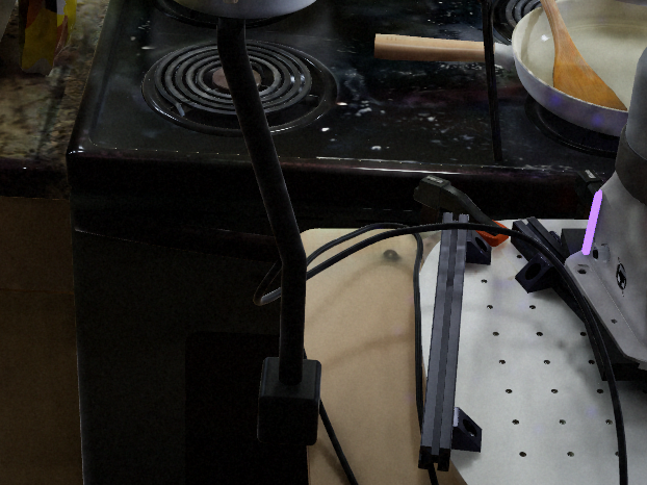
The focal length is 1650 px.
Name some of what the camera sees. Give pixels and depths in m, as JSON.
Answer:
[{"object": "wooden utensil", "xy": [566, 57], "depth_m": 1.936}]

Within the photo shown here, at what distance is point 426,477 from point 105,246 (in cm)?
61.6

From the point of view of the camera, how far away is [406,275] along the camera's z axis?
158.8 centimetres

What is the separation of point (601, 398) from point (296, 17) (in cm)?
82.7

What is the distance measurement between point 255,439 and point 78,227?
36.5 cm

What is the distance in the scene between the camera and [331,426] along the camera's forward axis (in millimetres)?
1380

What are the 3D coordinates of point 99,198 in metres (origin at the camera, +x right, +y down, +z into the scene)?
(-0.246, -0.048, 1.807)

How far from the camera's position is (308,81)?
1.92m

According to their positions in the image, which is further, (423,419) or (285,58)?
(285,58)

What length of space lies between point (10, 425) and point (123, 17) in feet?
1.78

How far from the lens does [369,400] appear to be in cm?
143.3

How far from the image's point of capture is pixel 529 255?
157.6cm

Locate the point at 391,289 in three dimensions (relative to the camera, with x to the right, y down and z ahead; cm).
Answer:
(6.5, 4.5, 156.8)

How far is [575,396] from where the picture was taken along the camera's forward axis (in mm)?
1422

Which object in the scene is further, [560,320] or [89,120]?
[89,120]

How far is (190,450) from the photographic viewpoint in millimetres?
2012

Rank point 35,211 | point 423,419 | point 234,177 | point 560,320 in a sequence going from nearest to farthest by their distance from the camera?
point 423,419 → point 560,320 → point 234,177 → point 35,211

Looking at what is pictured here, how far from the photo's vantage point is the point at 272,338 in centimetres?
191.1
